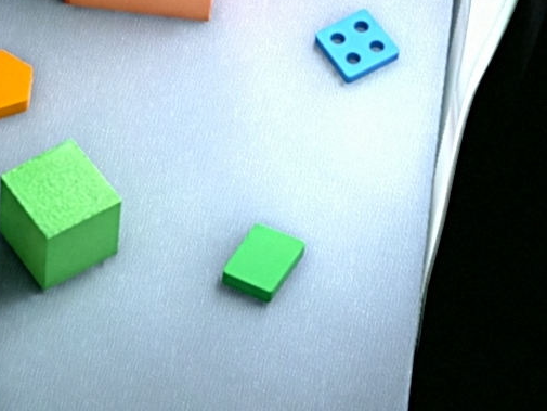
distance camera to the spot at x=372, y=387	6.7 ft
point-to-point distance the spot at x=433, y=129–the green textured block located at x=65, y=229	1.0 ft
distance camera to the green textured block located at x=65, y=229	6.7 ft
